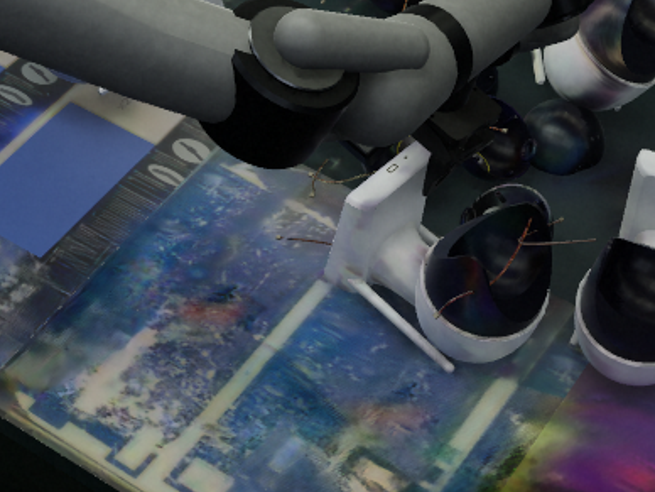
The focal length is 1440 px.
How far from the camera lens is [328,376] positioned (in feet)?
4.247

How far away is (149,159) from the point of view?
1.461 metres

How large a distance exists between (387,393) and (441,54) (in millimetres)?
442

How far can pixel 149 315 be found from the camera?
1336 millimetres

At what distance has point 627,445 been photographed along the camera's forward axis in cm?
125.1

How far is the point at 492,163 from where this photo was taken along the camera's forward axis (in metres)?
1.464

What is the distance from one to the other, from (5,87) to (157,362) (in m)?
0.397

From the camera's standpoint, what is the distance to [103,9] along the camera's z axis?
2.669 feet

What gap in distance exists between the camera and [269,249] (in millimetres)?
1388

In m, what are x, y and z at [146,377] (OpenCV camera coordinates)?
(-0.163, 0.118, 1.292)

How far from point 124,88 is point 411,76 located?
7.00 inches

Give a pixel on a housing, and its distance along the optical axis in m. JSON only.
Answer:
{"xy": [385, 239], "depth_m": 1.315}

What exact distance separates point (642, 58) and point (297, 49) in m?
0.657

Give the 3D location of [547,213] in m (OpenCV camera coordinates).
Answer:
(0.207, -0.030, 1.356)

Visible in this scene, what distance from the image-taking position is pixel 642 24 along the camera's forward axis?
4.729ft
